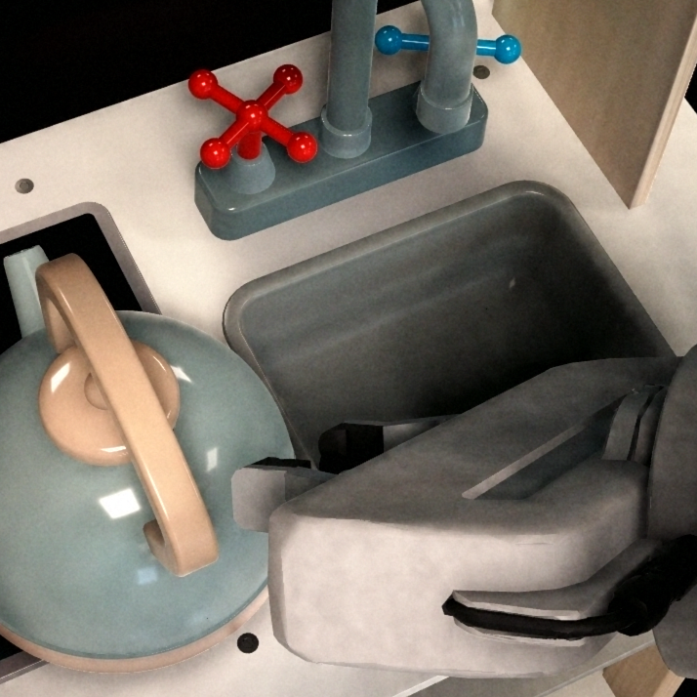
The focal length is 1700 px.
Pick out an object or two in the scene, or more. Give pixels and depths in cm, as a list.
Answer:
- red faucet handle (247, 138): 67.4 cm
- blue faucet handle (389, 42): 68.5 cm
- faucet spout (454, 88): 60.3 cm

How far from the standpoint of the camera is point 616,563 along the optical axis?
386 mm

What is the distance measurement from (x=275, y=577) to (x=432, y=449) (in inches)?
2.73

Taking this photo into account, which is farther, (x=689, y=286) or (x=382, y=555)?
(x=689, y=286)

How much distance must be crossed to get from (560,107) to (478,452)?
1.129 ft

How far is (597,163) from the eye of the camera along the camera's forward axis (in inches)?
29.01

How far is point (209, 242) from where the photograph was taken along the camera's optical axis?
2.317 feet

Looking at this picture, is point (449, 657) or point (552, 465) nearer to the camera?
point (449, 657)

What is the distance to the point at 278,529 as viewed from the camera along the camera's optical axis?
1.278 feet

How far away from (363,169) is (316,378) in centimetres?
9.5

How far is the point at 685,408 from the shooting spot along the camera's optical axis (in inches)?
16.19

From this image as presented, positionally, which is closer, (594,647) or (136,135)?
(594,647)

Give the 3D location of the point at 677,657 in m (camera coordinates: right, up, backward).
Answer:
(0.081, -0.076, -0.419)

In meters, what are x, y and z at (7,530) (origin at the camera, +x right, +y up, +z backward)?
(-0.113, -0.061, -0.565)

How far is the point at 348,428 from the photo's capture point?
20.24 inches

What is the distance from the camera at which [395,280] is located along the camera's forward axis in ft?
2.402

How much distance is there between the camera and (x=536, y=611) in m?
0.357

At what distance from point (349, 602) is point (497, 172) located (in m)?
0.382
